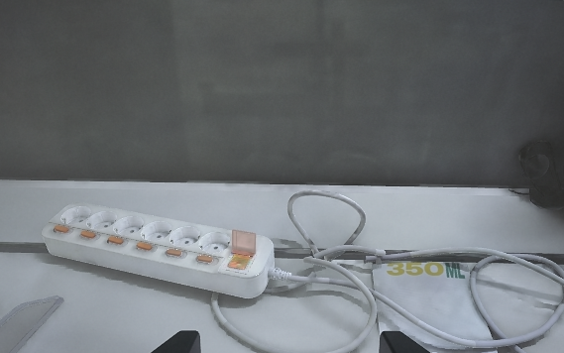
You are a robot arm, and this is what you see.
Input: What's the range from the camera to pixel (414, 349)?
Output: 85 millimetres
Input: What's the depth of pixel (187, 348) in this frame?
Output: 86 millimetres
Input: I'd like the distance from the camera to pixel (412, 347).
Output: 86 millimetres
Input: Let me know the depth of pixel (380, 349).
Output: 95 millimetres
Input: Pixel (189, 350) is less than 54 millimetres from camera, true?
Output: No
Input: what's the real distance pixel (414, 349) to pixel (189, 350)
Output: 42 millimetres
